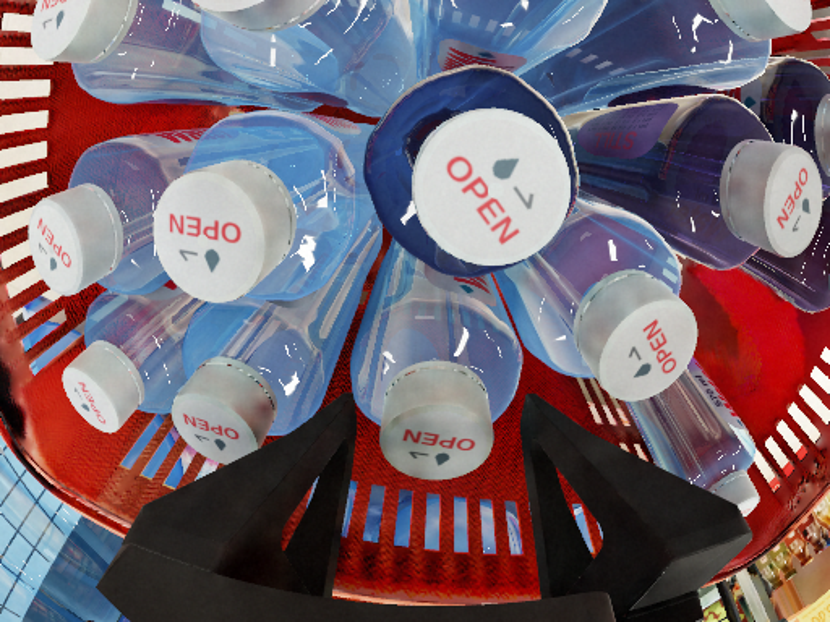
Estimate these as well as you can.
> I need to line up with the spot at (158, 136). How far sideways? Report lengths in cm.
Left 10.2 centimeters
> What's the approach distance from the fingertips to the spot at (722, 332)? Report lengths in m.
~0.109 meters
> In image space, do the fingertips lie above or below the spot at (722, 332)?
Below
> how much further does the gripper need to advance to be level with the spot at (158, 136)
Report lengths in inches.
~1.1 inches
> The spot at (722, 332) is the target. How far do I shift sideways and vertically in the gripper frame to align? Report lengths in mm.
Right 222 millimeters, down 33 millimeters
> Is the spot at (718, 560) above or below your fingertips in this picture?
Below
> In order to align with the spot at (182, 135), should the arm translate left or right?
Left
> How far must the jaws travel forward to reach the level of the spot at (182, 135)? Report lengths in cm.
~4.2 centimeters
